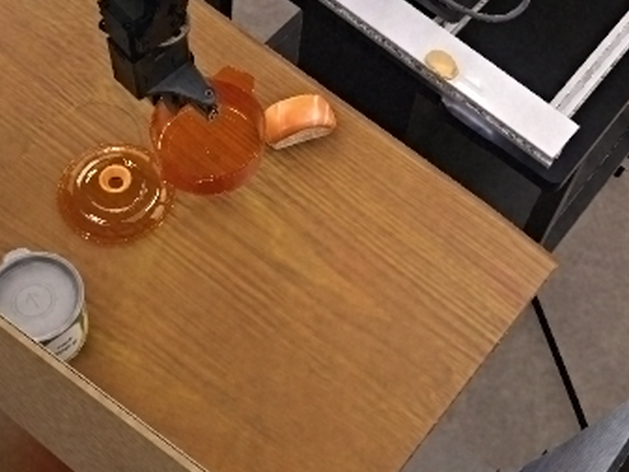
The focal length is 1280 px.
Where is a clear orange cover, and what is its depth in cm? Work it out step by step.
Position in the image: (109, 209)
Opposite edges: (87, 150), (139, 240)
Apparent size = √((139 − 87)² + (240 − 150)²) = 104 px
True size ≈ 8.3 cm
Depth = focal length × true size ÷ apparent size = 1280 × 8.3 ÷ 104 = 102.2 cm
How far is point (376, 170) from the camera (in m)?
1.036
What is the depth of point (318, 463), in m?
0.902
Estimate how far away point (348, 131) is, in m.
1.051
